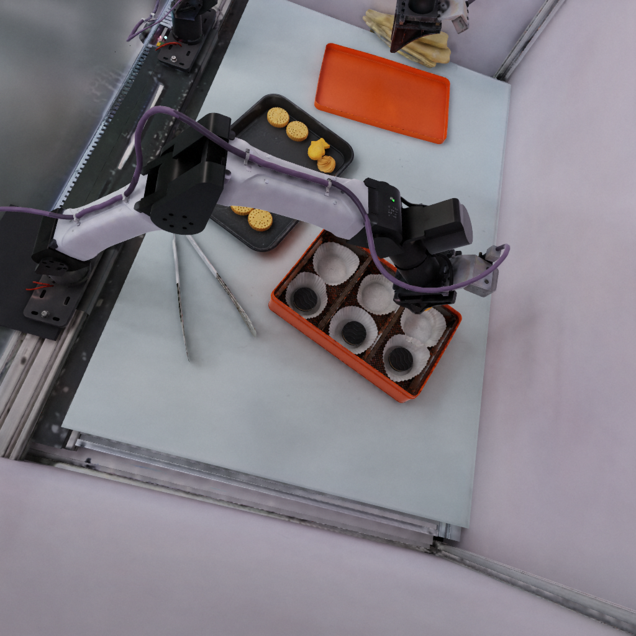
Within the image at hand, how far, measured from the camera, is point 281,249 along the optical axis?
0.869 metres

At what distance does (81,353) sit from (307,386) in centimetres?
39.6

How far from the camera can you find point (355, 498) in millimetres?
745

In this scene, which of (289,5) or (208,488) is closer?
(208,488)

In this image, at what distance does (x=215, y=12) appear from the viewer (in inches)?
39.82

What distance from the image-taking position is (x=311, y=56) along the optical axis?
3.455 feet

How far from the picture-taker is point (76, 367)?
0.741 m

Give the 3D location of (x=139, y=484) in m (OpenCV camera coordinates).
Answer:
(-0.299, 0.278, 0.732)

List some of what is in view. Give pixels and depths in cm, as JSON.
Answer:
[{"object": "shallow orange container", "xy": [384, 97], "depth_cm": 105.8}, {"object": "orange box", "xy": [387, 387], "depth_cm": 79.0}, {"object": "white round paper liner", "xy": [420, 352], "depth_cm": 84.3}, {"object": "round black cookie", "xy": [351, 335], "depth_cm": 82.2}]

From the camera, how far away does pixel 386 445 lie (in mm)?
786

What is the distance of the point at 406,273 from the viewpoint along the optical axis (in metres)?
0.657

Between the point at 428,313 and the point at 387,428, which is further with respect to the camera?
the point at 428,313

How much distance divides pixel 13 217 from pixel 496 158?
3.413ft

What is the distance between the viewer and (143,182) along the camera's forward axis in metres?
0.533

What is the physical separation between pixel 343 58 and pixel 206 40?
0.325 meters

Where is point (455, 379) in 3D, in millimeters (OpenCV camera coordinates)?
(269, 121, 854)

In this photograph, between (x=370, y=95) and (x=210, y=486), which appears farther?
(x=370, y=95)

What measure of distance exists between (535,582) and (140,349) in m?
0.671
